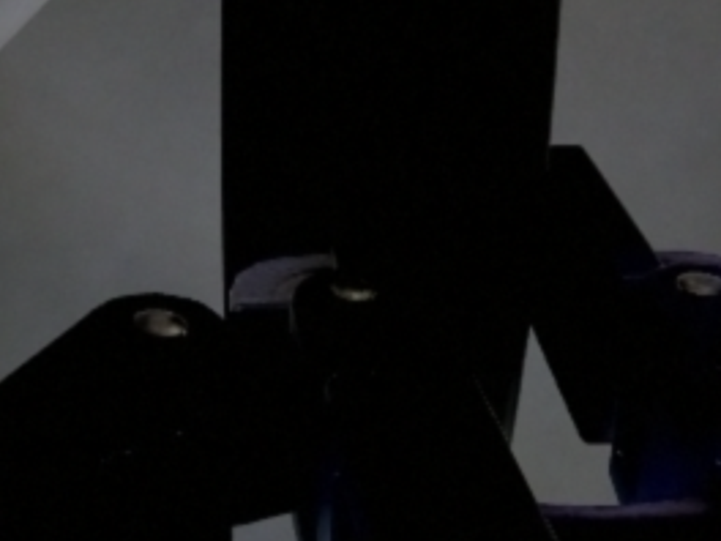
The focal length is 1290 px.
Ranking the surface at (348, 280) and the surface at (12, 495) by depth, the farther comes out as the surface at (348, 280).
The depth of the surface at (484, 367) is 162 mm.
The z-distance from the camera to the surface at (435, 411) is 100 mm.
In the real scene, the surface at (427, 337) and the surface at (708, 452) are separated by 26 mm, point to point.
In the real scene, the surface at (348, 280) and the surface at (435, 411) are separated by 30 mm, point to point.
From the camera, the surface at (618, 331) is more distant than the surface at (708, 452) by 32 mm.
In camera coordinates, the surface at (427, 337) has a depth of 119 mm.
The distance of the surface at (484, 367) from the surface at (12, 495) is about 78 mm.
